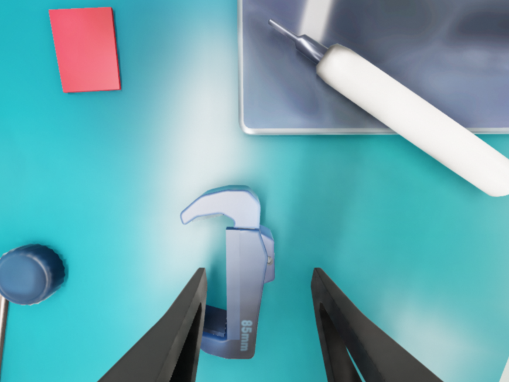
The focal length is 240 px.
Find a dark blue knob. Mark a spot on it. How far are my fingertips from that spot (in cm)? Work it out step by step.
Where the fingertips would meet: pixel (259, 276), depth ≈ 11.8 cm
Dark blue knob: pixel (34, 283), depth ≈ 12.8 cm
Ahead = object depth - fingertip depth = 12.8 - 11.8 = 1.0 cm
Right of the fingertips ≈ -11.9 cm
Down from the fingertips ≈ 0.8 cm
Straight-line distance = √(ahead² + right² + down²) = √(1.0² + (-11.9)² + 0.8²) = 12.0 cm
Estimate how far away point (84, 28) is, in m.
0.120
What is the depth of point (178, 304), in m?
0.087
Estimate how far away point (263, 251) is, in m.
0.114
